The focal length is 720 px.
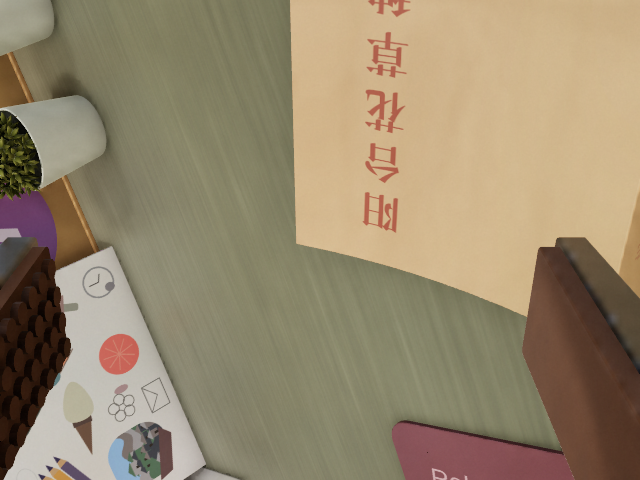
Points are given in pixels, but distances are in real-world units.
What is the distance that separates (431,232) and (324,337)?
0.154 metres

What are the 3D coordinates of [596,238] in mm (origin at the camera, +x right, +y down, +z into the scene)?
(99, -1, 256)

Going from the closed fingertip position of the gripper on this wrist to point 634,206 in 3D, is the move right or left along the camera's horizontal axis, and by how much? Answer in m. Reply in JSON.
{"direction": "right", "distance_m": 0.110}

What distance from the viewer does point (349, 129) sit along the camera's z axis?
302 mm

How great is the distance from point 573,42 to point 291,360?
295 mm

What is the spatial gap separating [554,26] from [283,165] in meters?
0.190

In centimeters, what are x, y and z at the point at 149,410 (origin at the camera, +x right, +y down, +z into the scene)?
(-14.1, 14.1, 59.2)

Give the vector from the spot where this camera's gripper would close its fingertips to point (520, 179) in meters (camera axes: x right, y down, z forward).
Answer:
(0.079, -0.027, 0.145)

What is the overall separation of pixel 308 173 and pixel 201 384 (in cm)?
30.1

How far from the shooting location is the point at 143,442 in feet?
1.934

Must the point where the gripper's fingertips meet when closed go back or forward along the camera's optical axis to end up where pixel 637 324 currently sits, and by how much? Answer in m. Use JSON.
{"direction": "back", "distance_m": 0.035}

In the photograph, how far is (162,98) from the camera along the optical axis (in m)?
0.447

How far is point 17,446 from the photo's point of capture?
96 mm

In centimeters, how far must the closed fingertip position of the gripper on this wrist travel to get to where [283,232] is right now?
29.9

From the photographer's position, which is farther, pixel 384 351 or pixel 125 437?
pixel 125 437

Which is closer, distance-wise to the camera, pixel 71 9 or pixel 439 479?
pixel 439 479

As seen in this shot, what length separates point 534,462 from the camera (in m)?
0.359

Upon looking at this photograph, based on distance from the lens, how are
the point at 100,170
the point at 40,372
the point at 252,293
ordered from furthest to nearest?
the point at 100,170, the point at 252,293, the point at 40,372

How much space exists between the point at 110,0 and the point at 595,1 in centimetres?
31.3

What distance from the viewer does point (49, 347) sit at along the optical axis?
108mm

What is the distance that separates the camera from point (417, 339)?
15.11 inches

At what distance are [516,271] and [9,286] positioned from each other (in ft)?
0.736

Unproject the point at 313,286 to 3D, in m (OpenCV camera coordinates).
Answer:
(-0.004, 0.028, 0.424)

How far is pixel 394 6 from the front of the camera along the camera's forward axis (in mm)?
269

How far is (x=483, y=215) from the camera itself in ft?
0.938

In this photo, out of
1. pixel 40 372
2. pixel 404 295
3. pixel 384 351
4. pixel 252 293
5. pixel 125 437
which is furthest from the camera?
pixel 125 437
